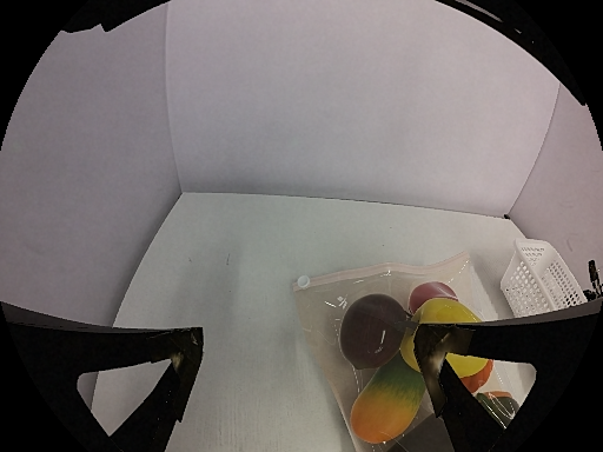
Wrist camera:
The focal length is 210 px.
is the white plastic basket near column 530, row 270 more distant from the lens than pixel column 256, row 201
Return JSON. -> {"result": false}
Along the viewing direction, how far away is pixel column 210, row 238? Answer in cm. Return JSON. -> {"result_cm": 34.2}
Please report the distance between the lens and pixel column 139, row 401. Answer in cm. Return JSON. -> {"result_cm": 13.0}
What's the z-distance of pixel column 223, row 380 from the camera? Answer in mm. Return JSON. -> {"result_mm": 180}
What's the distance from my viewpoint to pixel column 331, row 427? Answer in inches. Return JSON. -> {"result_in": 5.9}
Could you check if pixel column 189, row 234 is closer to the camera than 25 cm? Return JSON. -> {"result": false}
